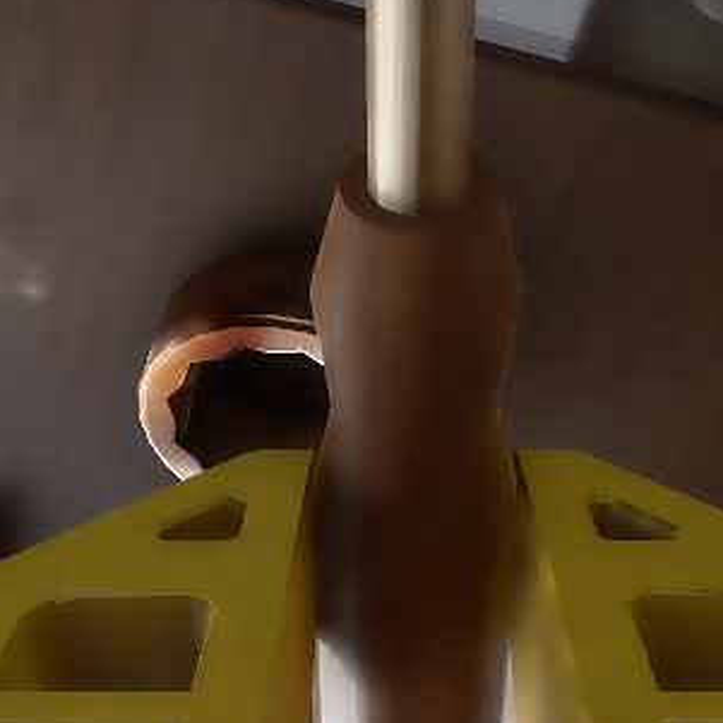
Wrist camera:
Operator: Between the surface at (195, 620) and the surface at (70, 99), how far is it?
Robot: roughly 0.071 metres
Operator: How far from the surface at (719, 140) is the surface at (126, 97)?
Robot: roughly 0.055 metres
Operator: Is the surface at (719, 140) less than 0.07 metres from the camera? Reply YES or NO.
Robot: NO
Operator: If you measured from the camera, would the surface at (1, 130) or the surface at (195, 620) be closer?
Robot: the surface at (195, 620)
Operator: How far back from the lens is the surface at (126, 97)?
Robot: roughly 0.150 metres
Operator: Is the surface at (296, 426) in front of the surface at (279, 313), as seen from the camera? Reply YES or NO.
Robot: NO
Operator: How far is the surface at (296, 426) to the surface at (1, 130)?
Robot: roughly 0.045 metres
